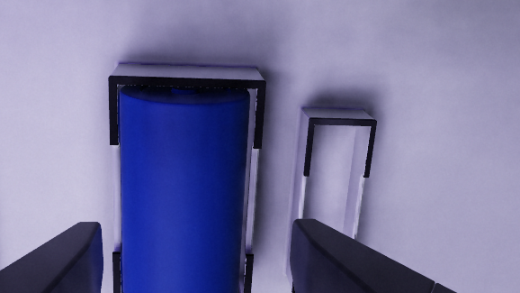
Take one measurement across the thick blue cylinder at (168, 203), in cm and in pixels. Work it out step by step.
True size: about 3.1 cm
Edges: (121, 202), (243, 206)
Apparent size = sqrt((243 - 121)^2 + (206 - 202)^2) = 122 px
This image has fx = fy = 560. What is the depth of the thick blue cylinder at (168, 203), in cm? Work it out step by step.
Depth = focal length * true size / apparent size = 560 * 3.1 / 122 = 14.2 cm
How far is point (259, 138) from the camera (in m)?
0.14
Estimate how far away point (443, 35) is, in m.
0.15
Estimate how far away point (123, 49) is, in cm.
15.2
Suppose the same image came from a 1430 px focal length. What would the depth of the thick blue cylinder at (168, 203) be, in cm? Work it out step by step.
Depth = focal length * true size / apparent size = 1430 * 3.1 / 122 = 36.3 cm
